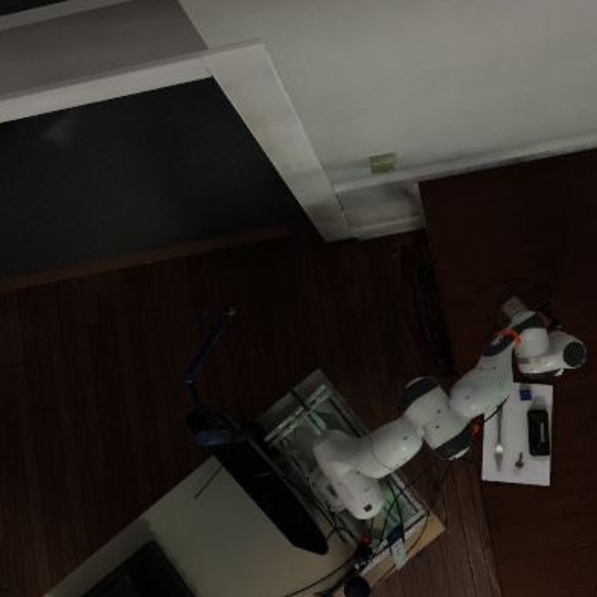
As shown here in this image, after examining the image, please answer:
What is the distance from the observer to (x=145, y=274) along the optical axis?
3982mm

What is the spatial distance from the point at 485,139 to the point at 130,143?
1817 mm

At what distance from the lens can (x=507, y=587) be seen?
2951 mm

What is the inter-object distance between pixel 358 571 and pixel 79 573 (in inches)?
34.55

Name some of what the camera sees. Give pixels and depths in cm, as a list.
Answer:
- white sheet (527, 424): 297.6 cm

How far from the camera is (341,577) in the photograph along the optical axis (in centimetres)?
299.3

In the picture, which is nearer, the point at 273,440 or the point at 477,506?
the point at 273,440

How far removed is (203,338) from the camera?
3924 millimetres

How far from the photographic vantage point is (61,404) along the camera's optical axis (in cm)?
397.6

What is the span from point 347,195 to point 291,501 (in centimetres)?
98.5

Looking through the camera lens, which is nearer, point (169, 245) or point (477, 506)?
point (477, 506)

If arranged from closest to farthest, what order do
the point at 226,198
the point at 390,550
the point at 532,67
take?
1. the point at 532,67
2. the point at 390,550
3. the point at 226,198

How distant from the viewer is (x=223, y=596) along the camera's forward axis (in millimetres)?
3031

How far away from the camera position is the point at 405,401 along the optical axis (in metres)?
2.463

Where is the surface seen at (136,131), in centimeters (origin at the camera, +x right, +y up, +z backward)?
(-68.8, 70.6, -404.2)

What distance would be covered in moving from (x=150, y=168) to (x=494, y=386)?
2.067m

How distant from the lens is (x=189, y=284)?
12.971ft

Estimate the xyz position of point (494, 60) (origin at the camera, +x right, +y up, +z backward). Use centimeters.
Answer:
(42.3, 51.4, -206.1)
